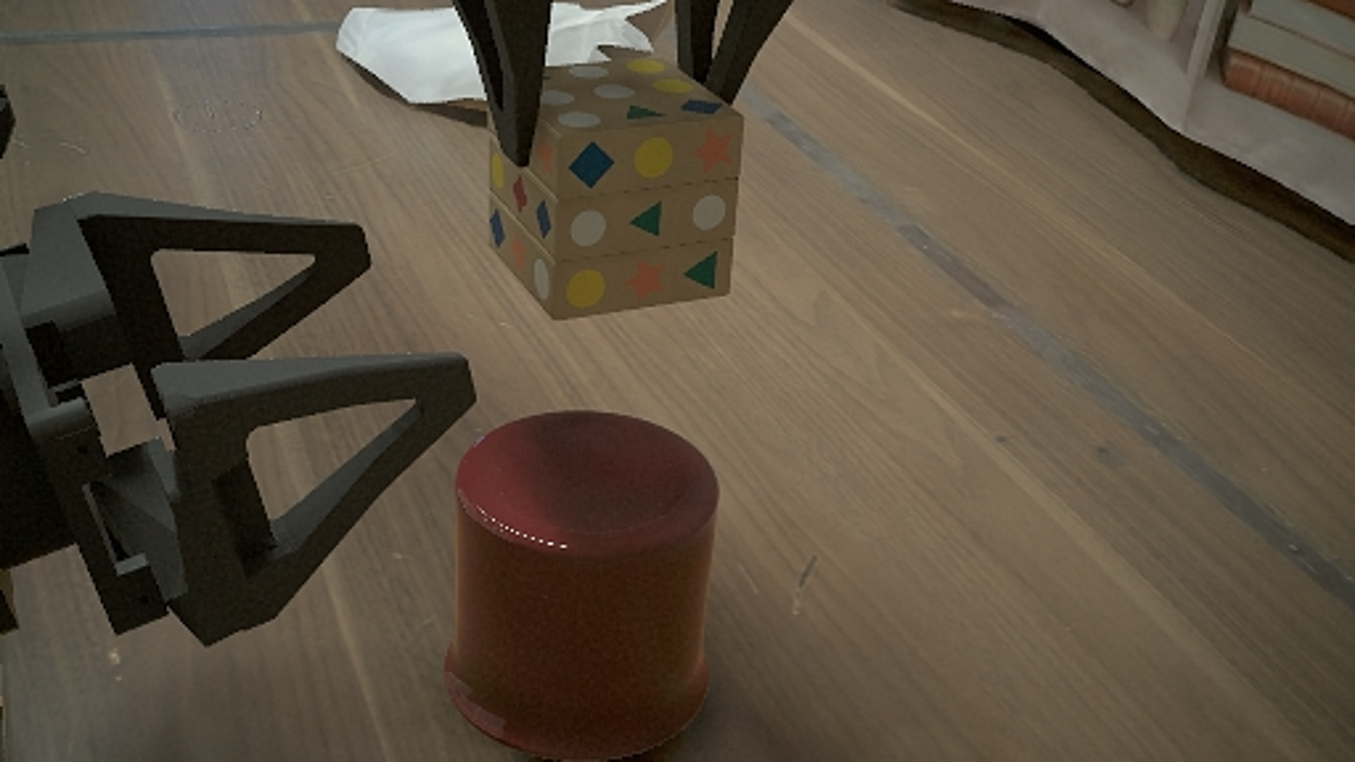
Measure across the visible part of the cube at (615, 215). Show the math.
Real size ≈ 7.8 cm
Opposite edges: (615, 61), (615, 311)
Size in the image = 311 − 61 = 250 px
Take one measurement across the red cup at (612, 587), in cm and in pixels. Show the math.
Real size ≈ 7.8 cm
Opposite edges: (455, 578), (708, 593)
Size in the image = √((708 − 455)² + (593 − 578)²) = 253 px
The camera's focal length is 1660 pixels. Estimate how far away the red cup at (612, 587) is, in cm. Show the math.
Distance = focal length × real size ÷ size in the image = 1660 × 7.8 ÷ 253 = 51.2 cm
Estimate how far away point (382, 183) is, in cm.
89.9
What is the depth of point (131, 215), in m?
0.455
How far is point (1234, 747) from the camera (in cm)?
54.9
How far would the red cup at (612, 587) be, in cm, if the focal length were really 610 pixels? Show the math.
Distance = focal length × real size ÷ size in the image = 610 × 7.8 ÷ 253 = 18.8 cm
